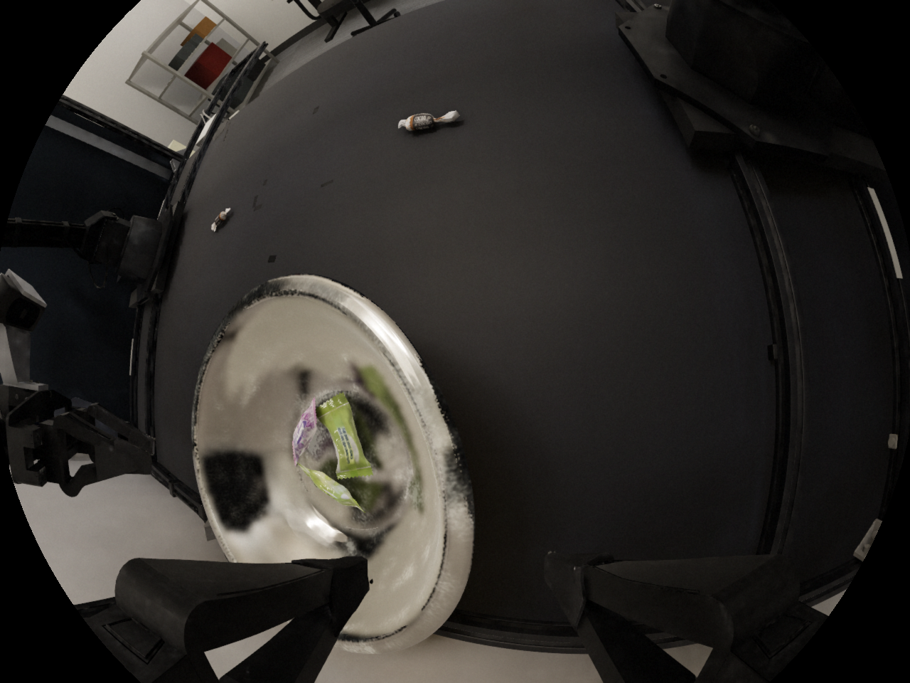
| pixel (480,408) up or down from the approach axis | up |
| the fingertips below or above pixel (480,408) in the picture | below |
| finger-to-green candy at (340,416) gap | 158 mm |
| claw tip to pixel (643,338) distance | 161 mm |
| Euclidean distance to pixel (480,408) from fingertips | 118 mm |
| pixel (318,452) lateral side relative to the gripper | left |
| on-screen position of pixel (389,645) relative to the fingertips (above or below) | below |
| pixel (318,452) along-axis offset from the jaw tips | 150 mm |
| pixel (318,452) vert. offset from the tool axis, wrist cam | up: 4 mm |
